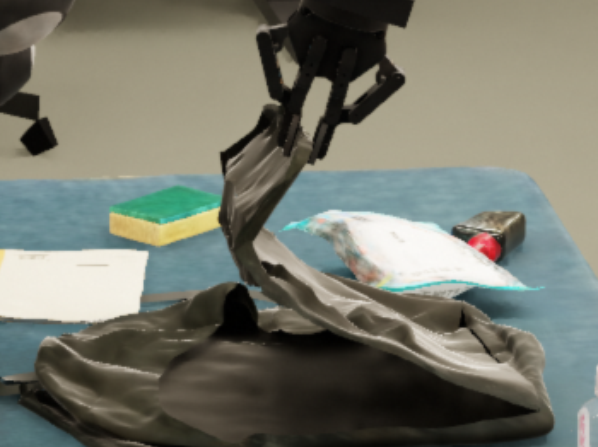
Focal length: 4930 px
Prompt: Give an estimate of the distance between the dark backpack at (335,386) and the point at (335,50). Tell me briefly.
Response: 33 cm or so.

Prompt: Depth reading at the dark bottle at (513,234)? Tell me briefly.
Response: Approximately 459 cm.

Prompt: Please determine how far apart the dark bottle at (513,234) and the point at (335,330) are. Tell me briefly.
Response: Straight line: 62 cm.

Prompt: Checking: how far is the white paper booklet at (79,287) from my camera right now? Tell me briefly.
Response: Somewhere near 449 cm.

